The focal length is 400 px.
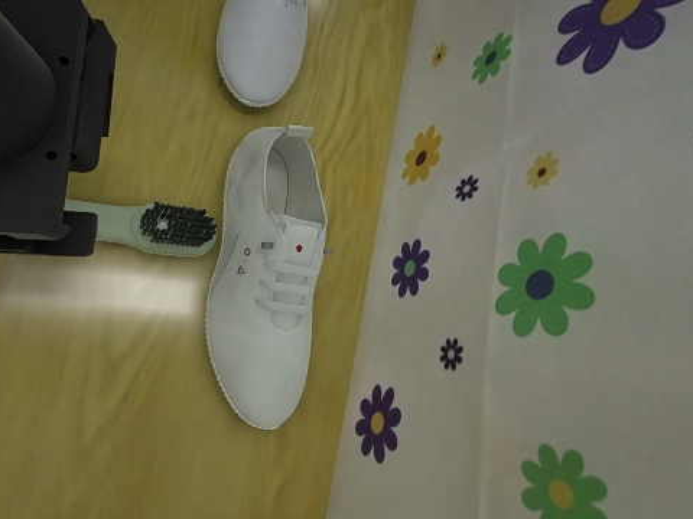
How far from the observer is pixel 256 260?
1.061 feet

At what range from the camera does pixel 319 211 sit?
0.350m

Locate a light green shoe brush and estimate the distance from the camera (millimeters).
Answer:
(194, 240), 319 millimeters

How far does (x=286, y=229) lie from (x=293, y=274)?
0.036 meters

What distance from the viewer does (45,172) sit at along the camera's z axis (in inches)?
6.10

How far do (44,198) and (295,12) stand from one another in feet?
1.064

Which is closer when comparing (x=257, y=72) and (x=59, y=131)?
(x=59, y=131)

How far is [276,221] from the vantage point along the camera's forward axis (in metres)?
0.315

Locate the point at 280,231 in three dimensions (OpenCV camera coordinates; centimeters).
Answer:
(-5.5, -2.2, 31.4)

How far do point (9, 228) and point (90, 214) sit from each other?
0.035 meters

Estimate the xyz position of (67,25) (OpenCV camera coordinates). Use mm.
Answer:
(-115, -95, 164)

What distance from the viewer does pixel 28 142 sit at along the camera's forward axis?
0.496 ft

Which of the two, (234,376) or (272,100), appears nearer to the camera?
(234,376)

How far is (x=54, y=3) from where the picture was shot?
164mm

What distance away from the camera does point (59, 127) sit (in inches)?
6.23

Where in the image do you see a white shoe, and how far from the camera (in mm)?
(275,297), 326 mm

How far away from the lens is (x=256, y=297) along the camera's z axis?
326 millimetres

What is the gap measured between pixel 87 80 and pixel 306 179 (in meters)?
0.205

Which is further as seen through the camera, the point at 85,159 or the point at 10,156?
the point at 85,159
